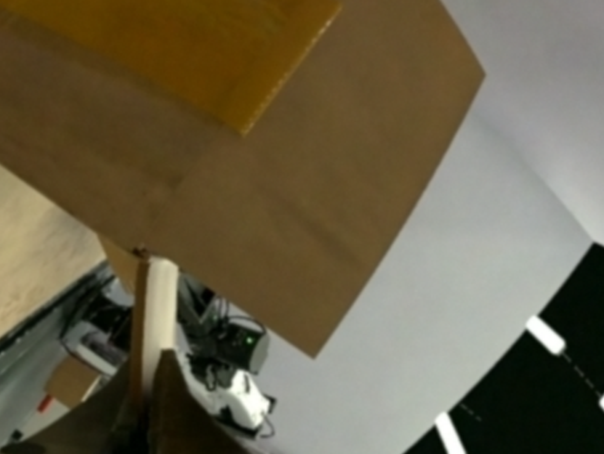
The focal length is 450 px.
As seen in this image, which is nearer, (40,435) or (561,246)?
(40,435)

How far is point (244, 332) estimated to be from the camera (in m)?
0.598

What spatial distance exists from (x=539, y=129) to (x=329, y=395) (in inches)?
32.74

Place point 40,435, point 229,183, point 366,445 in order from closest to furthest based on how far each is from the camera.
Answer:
point 40,435, point 229,183, point 366,445

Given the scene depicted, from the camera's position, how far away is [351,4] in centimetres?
10.1

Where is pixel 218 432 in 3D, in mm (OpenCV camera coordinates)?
(-14, 37, 74)

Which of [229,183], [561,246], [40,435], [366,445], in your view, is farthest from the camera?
[366,445]

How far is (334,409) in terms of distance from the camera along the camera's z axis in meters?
1.172

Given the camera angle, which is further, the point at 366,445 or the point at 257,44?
the point at 366,445

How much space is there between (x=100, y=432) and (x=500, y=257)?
3.803 ft

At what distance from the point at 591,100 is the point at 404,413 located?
0.942 m

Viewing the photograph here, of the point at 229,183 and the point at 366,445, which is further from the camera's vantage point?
the point at 366,445

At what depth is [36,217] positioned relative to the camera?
361 mm

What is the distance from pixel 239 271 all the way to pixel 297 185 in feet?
0.076

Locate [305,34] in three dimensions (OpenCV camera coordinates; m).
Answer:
(0.002, -0.042, 0.094)

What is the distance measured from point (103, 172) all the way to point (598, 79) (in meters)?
0.625

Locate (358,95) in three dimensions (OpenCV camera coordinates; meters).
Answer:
(0.014, -0.031, 0.106)

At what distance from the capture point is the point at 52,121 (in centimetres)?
8.0

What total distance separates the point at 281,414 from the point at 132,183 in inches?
47.54

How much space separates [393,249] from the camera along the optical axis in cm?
108.0

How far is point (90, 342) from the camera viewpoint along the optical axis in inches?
42.19

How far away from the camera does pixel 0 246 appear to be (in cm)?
31.8

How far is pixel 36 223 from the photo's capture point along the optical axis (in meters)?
0.369
